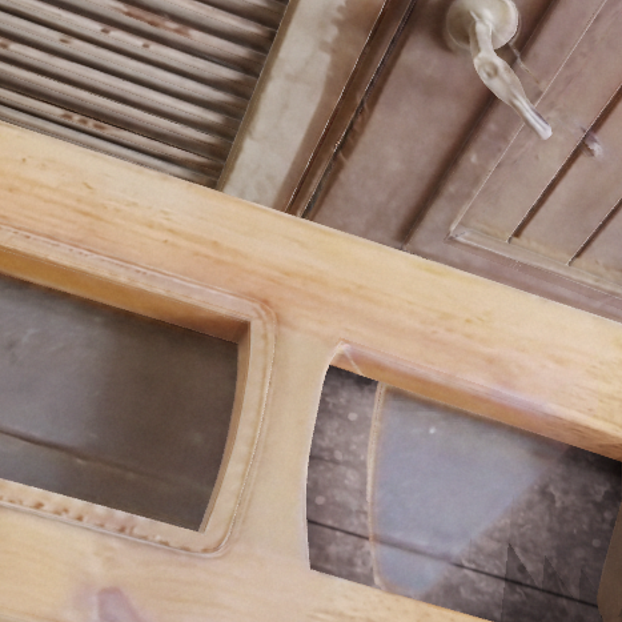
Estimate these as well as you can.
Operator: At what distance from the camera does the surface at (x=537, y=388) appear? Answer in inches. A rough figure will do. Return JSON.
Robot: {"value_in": 31}
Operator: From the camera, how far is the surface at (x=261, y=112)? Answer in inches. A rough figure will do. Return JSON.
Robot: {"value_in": 38}
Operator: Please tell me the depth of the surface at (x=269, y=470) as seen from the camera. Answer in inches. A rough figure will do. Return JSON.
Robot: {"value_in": 27}
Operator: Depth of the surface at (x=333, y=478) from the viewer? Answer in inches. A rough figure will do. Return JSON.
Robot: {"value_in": 30}
